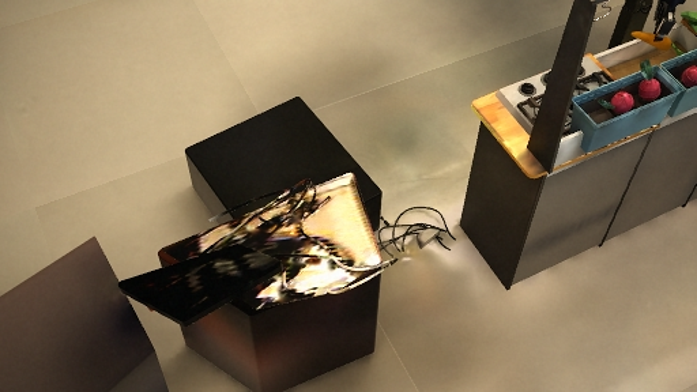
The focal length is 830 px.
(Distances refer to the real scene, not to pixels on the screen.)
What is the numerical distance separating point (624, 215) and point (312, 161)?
0.957 metres

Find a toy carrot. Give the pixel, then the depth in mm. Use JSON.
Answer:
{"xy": [665, 45], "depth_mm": 2229}

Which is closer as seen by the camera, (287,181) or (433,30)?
(287,181)

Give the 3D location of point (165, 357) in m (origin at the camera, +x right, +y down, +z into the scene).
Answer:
(-0.518, 0.456, 2.352)

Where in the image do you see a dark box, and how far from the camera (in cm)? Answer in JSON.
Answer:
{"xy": [308, 302], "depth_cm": 197.2}

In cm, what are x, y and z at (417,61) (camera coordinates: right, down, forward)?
(25.5, -49.8, 309.0)

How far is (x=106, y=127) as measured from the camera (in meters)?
2.871

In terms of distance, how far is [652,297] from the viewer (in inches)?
98.23

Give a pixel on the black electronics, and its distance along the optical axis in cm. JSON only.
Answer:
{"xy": [233, 271], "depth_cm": 191.9}

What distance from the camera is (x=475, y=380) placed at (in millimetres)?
2323

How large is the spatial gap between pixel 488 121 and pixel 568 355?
0.737 metres

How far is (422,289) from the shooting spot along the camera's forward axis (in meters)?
2.498

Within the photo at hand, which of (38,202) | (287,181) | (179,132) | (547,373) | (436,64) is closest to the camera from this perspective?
(547,373)

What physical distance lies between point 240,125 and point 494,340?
1022 millimetres

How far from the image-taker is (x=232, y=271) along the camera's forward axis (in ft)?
6.296

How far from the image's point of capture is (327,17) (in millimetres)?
3232

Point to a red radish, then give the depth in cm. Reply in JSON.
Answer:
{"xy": [645, 93], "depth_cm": 200.6}

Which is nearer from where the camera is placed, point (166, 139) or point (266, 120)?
point (266, 120)

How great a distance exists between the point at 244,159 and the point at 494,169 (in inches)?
30.20

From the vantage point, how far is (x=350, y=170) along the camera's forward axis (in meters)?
2.524

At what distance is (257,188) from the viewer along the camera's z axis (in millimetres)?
2479
